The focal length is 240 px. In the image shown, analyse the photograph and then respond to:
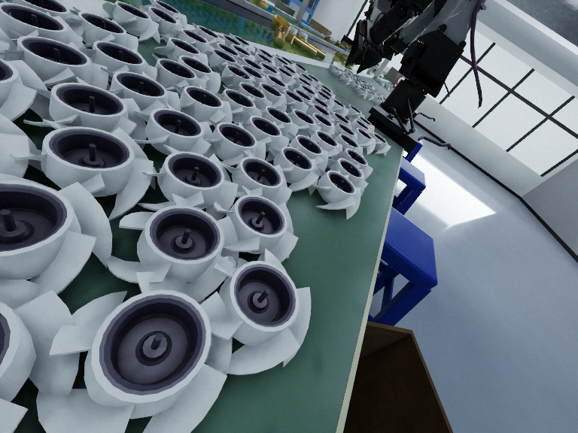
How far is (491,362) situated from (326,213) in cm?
182.1

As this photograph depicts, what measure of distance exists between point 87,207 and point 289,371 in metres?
0.086

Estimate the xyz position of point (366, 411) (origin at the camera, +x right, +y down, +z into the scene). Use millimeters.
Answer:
(159, 399, 494)

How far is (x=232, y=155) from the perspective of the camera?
0.457 feet

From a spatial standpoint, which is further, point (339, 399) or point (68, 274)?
point (339, 399)

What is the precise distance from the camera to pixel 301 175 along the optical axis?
158 millimetres

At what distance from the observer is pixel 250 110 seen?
0.605ft

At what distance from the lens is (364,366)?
21.01 inches

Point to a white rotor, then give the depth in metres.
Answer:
(92, 157), 0.089 metres

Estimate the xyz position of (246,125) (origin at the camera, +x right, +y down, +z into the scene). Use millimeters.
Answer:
(-30, -63, 168)

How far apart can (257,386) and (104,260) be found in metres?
0.063

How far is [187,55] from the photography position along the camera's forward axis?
0.200 m

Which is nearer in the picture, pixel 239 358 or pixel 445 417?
pixel 239 358

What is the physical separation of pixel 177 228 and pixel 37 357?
4.7 centimetres

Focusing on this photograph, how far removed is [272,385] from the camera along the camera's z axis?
79 millimetres

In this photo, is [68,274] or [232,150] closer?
[68,274]

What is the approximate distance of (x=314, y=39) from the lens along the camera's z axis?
1.292 m

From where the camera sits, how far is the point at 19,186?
6.7 centimetres
